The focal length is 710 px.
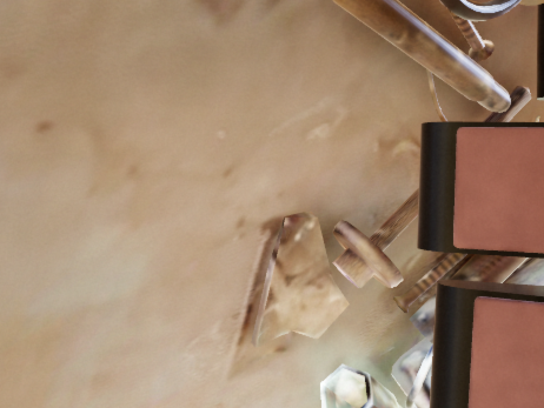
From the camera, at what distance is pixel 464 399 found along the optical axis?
0.136 metres

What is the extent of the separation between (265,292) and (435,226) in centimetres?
5.9

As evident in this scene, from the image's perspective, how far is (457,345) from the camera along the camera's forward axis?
13.7cm

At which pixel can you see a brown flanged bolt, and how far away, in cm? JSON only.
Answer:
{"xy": [364, 259], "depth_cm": 17.4}

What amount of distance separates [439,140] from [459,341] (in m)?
0.039

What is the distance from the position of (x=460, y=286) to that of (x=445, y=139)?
0.095 feet

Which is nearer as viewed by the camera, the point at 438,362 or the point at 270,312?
the point at 438,362

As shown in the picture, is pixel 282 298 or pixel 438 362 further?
pixel 282 298

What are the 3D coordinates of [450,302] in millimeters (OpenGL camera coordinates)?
(34, -19, -138)

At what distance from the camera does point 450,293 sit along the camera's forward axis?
0.453ft

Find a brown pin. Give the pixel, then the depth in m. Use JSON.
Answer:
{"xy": [377, 6], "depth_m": 0.143}

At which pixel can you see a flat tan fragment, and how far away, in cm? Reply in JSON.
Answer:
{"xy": [287, 289], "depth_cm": 18.8}

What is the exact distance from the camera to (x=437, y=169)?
0.141 metres

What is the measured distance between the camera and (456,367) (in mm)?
137

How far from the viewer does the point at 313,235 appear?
18.0 centimetres

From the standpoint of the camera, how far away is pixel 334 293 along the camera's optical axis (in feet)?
0.649

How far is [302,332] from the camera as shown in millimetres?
202

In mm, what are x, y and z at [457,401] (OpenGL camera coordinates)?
(35, -38, -137)

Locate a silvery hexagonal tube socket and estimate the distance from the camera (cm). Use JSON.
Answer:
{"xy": [356, 406], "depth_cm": 24.1}

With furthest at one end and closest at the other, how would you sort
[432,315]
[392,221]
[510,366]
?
1. [432,315]
2. [392,221]
3. [510,366]

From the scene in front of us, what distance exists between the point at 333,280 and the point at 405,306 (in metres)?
0.033
